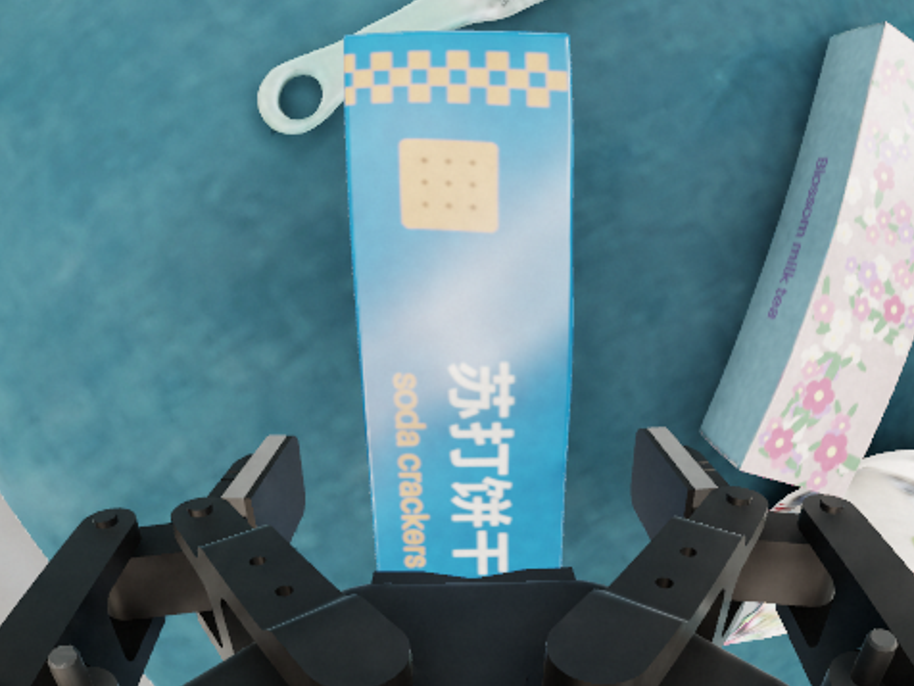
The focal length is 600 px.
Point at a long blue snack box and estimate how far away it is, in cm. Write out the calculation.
Position in the image: (498, 335)
Edges: (355, 304), (574, 304)
Apparent span = 574 - 355 = 219 px
Physical span ≈ 4.9 cm
Distance from the camera = focal length * physical span / apparent span = 600 * 4.9 / 219 = 13.4 cm
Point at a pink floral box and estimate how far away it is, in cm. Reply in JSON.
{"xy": [807, 352], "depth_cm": 19.4}
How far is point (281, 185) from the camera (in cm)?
22.0
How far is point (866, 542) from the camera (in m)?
0.082
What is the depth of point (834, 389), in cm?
19.7
